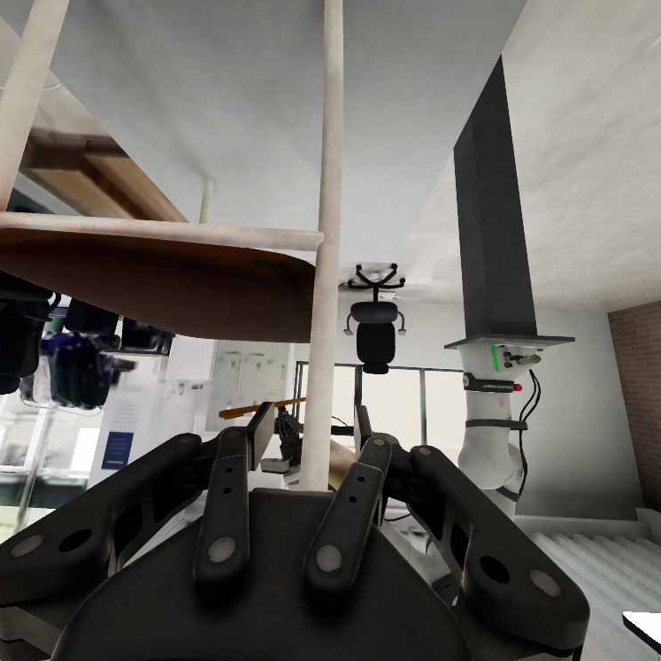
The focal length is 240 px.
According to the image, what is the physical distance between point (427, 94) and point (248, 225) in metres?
0.599

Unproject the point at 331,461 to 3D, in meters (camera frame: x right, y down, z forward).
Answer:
(0.000, 0.245, 0.451)

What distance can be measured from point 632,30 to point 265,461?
6.248ft

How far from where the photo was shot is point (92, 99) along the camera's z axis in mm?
457

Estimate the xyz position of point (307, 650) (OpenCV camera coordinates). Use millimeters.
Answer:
(-4, 60, 45)

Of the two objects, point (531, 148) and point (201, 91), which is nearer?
point (201, 91)

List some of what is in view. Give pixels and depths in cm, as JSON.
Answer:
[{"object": "school chair", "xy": [179, 272], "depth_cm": 20.9}]

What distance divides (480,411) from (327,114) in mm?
760

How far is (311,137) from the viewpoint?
1.684 feet

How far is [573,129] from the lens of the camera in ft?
3.872

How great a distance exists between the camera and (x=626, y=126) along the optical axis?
3.795ft

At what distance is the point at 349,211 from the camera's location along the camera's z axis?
73.2cm

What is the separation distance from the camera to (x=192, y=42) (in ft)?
1.224

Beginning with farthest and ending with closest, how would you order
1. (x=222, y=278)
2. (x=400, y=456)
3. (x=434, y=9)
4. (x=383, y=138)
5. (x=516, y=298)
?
(x=516, y=298) → (x=383, y=138) → (x=434, y=9) → (x=222, y=278) → (x=400, y=456)

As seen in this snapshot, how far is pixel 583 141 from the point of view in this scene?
48.50 inches

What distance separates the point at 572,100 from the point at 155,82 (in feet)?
5.266

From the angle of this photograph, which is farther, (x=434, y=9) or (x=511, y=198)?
(x=511, y=198)

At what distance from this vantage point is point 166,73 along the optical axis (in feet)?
1.357
